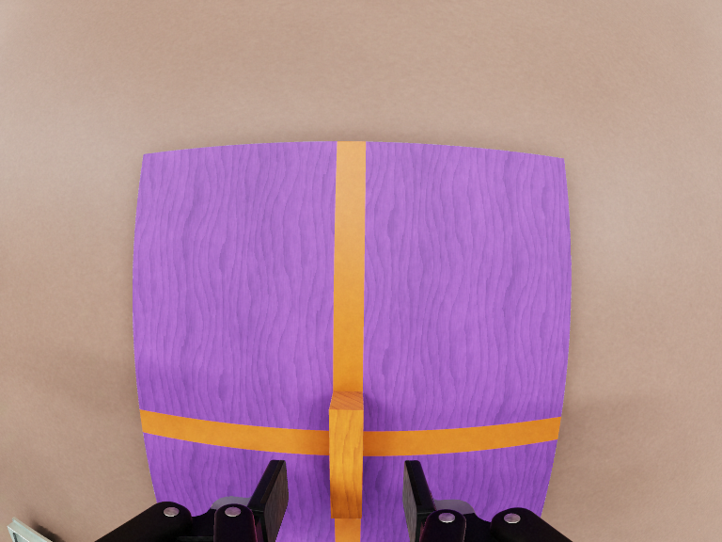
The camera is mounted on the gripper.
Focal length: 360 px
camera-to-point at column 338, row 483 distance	14 cm
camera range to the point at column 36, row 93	19 cm
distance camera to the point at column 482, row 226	17 cm
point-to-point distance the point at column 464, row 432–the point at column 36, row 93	40 cm
